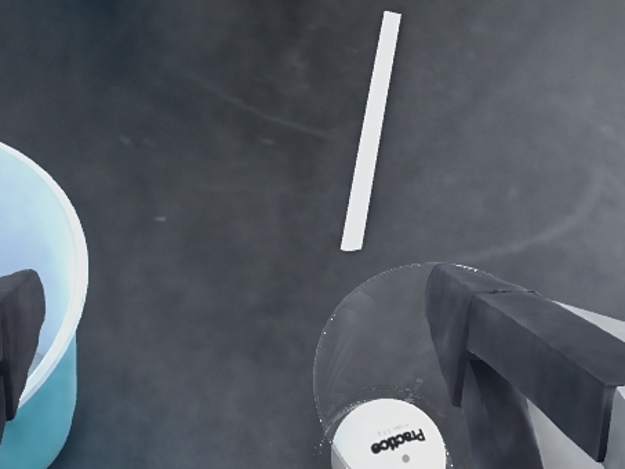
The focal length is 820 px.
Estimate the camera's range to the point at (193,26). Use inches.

16.0 in

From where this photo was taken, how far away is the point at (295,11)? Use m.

0.419 m

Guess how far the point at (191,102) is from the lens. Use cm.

38.2 cm

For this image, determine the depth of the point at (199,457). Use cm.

30.2 cm

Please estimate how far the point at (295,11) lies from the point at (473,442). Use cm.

31.5 cm

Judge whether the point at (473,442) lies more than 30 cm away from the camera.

no

